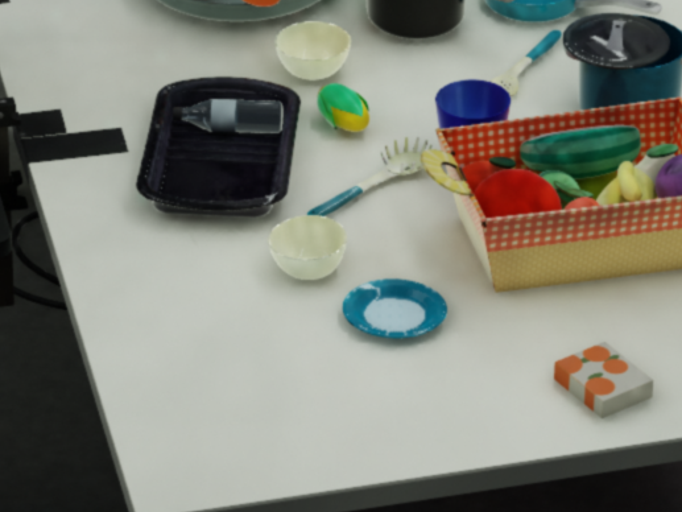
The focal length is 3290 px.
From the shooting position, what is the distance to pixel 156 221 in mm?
3352

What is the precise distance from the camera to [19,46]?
3.640m

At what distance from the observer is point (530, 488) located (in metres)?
4.247

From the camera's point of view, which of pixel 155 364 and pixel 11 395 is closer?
pixel 155 364

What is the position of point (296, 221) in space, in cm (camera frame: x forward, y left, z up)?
(329.1, 4.5, 3.5)

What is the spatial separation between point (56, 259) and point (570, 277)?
51.7cm

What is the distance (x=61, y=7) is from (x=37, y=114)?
0.230 metres

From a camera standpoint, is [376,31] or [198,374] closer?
[198,374]

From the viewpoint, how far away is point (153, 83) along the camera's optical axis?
11.728ft

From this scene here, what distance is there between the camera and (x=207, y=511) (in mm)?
2966

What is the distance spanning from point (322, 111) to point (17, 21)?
40.9cm

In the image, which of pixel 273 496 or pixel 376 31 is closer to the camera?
pixel 273 496

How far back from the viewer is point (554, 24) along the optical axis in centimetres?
368.1

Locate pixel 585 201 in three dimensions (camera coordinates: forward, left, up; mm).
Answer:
(3230, -239, 54)

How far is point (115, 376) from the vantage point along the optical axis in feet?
10.270

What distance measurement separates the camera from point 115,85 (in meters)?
3.572

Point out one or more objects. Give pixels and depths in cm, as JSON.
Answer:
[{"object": "small teal plate", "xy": [368, 314], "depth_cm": 321.0}, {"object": "teal frying pan", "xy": [542, 1], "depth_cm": 371.8}, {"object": "small clear bottle", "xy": [214, 120], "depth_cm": 346.7}, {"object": "small box", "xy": [608, 382], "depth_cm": 308.9}]

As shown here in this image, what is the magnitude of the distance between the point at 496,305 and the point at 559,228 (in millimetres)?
100
